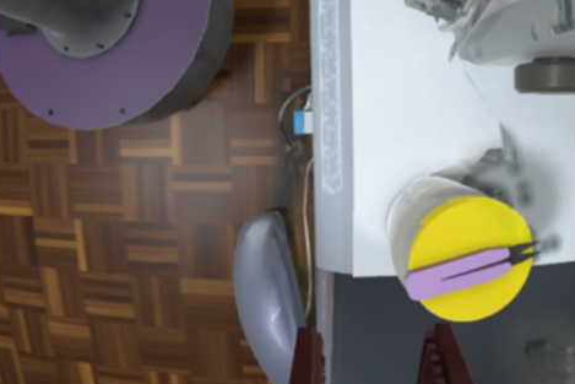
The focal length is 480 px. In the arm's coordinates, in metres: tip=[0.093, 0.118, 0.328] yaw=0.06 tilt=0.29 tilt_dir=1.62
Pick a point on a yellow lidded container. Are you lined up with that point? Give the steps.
Yellow lidded container: at (403, 216)
Where the gripper would land: (335, 171)
Gap right in the picture: about 0.056 m
Gap up in the picture: about -0.027 m
Picture right, in the arm's axes = (cos(yaw), sin(yaw)) = (cos(0.06), sin(0.06)) = (0.998, 0.060)
Picture up, in the arm's axes = (-sin(yaw), cos(yaw)) = (-0.060, 0.998)
Move = gap right * picture right + gap up * picture up = 0.056 * (0.998, 0.060) + (-0.027) * (-0.060, 0.998) = (0.058, -0.024) m
Target = tip + move = (0.093, 0.118) + (0.058, -0.024) = (0.151, 0.094) m
Length of the move = sqrt(0.058^2 + (-0.024)^2) = 0.063 m
Lined up (within 0.02 m)? 0.063 >= 0.02, so no
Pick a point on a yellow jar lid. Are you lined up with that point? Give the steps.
Yellow jar lid: at (483, 226)
Where the gripper would land: (335, 171)
Gap right in the picture: about 0.116 m
Gap up in the picture: about -0.028 m
Picture right, in the arm's axes = (cos(yaw), sin(yaw)) = (cos(0.06), sin(0.06)) = (0.998, 0.060)
Picture up, in the arm's axes = (-sin(yaw), cos(yaw)) = (-0.060, 0.998)
Move = gap right * picture right + gap up * picture up = 0.116 * (0.998, 0.060) + (-0.028) * (-0.060, 0.998) = (0.117, -0.021) m
Target = tip + move = (0.093, 0.118) + (0.117, -0.021) = (0.210, 0.097) m
Length of the move = sqrt(0.117^2 + (-0.021)^2) = 0.119 m
Lined up (within 0.02 m)? 0.119 >= 0.02, so no
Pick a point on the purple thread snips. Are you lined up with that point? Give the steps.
Purple thread snips: at (449, 279)
Where the gripper would land: (335, 171)
Gap right in the picture: about 0.087 m
Gap up in the picture: about -0.068 m
Picture right, in the arm's axes = (cos(yaw), sin(yaw)) = (cos(0.06), sin(0.06)) = (0.998, 0.060)
Picture up, in the arm's axes = (-sin(yaw), cos(yaw)) = (-0.060, 0.998)
Move = gap right * picture right + gap up * picture up = 0.087 * (0.998, 0.060) + (-0.068) * (-0.060, 0.998) = (0.091, -0.063) m
Target = tip + move = (0.093, 0.118) + (0.091, -0.063) = (0.184, 0.055) m
Length of the move = sqrt(0.091^2 + (-0.063)^2) = 0.111 m
Lined up (within 0.02 m)? 0.111 >= 0.02, so no
